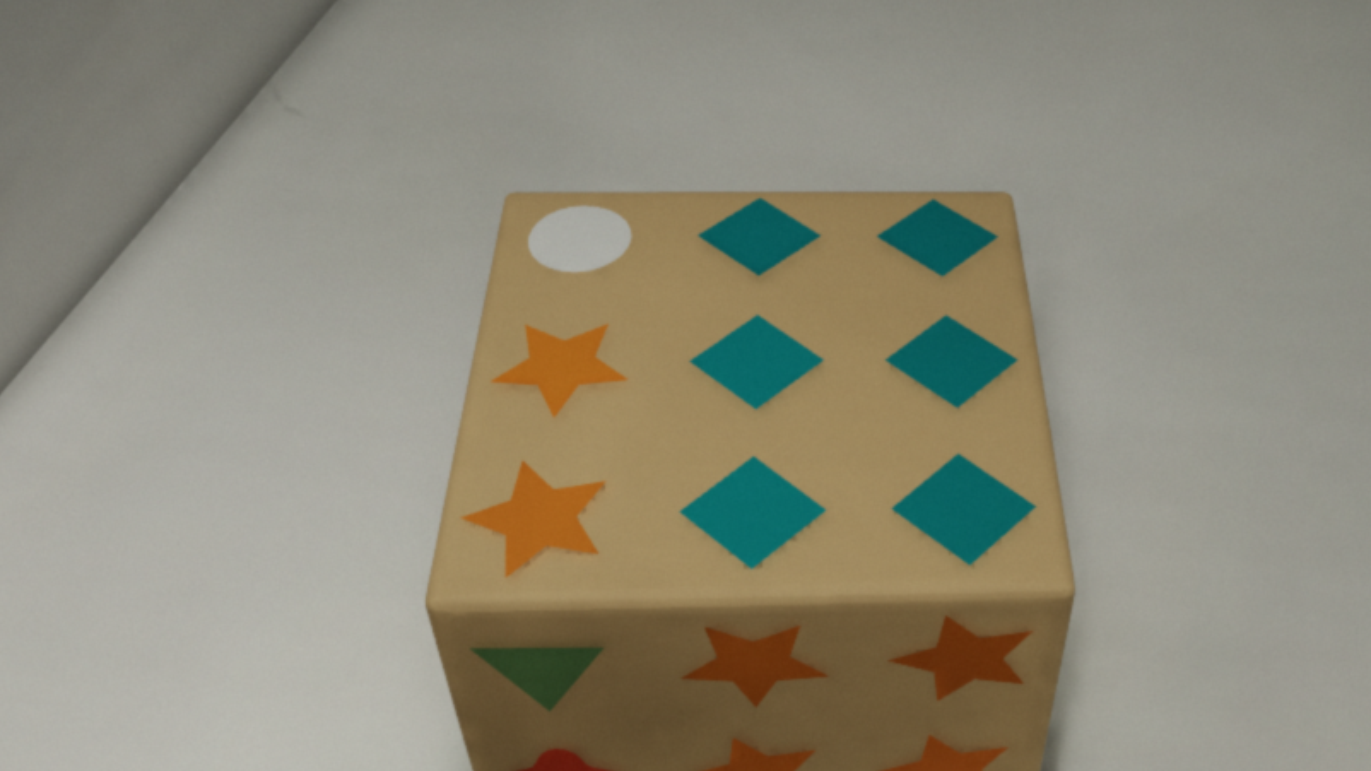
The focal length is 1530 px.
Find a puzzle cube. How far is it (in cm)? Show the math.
Position in the image: (828, 684)
Endpoints: (435, 546), (1067, 546)
Span in the image = 1067 − 435 = 632 px
Actual span ≈ 5.6 cm
Depth = focal length × actual span ÷ span in the image = 1530 × 5.6 ÷ 632 = 13.6 cm
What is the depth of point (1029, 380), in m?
0.151
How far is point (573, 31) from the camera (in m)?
0.299
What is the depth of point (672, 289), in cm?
16.0
